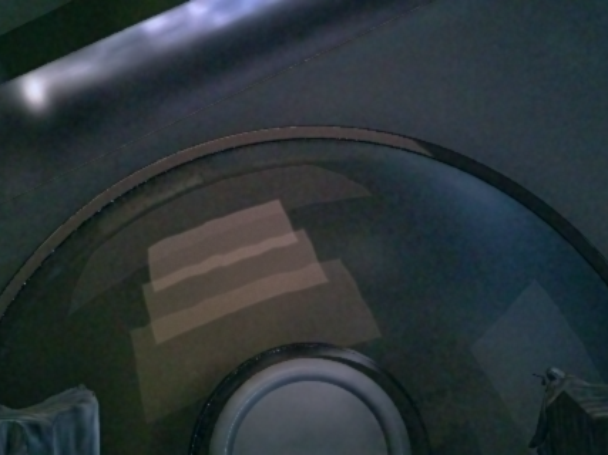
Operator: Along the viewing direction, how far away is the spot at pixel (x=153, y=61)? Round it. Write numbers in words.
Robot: sixteen centimetres
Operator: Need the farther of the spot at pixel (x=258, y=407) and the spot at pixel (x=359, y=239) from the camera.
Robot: the spot at pixel (x=359, y=239)
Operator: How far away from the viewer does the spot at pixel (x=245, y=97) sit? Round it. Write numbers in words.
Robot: sixteen centimetres
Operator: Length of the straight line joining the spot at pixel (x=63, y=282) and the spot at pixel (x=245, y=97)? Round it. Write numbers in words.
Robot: five centimetres
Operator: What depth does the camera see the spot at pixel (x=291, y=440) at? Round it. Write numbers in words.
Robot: eleven centimetres
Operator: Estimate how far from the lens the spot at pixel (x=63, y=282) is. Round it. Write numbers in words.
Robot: fourteen centimetres
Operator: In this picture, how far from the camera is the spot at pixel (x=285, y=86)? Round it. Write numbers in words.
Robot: sixteen centimetres
